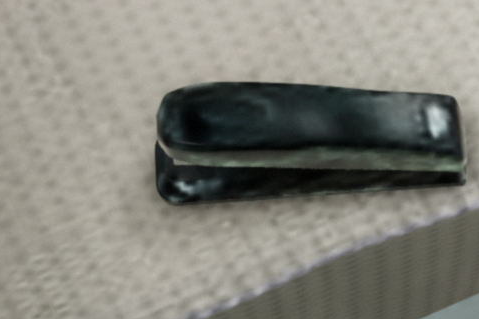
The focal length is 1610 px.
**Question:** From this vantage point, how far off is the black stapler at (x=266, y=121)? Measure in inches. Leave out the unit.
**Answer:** 23.5

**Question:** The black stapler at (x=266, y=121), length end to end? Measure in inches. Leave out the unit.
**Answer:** 4.6

